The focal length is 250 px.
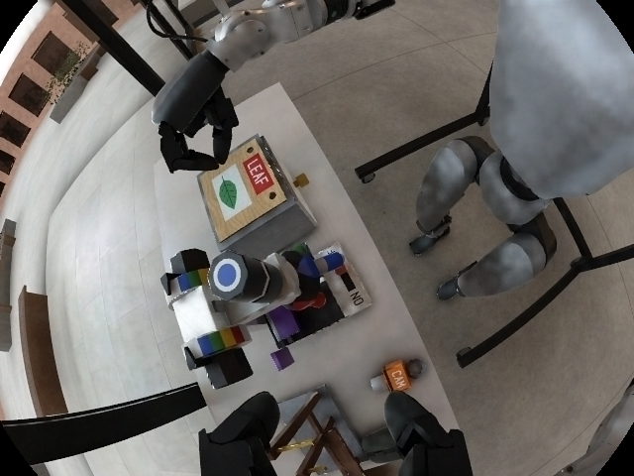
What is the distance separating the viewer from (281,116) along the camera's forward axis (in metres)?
0.49

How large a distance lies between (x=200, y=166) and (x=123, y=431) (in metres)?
0.41

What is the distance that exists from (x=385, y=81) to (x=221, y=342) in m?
1.66

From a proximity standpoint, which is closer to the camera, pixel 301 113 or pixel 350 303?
pixel 350 303

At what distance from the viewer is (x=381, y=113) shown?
128.8 centimetres

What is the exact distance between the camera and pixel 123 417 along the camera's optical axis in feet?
0.77

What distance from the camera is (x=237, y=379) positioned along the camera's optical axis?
0.18m

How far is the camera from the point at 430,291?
1.01 m

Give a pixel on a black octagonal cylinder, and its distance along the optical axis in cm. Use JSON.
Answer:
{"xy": [245, 282], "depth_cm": 14.1}

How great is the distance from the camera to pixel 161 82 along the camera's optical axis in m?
0.93

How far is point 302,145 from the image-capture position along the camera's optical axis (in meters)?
0.46

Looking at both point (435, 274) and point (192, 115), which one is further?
point (435, 274)

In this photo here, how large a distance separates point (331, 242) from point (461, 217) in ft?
3.04

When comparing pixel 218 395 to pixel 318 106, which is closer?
pixel 218 395

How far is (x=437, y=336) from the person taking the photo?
3.108 feet

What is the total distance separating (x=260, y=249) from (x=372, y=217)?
2.811ft

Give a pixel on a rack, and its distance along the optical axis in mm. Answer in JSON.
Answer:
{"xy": [318, 409], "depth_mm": 323}

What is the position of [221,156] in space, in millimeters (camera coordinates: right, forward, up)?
(-112, 270, 95)

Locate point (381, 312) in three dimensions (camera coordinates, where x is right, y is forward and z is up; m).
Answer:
(0.096, 0.353, -0.110)

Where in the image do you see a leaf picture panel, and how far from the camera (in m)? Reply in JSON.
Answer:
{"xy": [231, 190], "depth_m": 0.327}

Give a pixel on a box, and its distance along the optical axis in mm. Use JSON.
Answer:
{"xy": [302, 220], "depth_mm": 360}
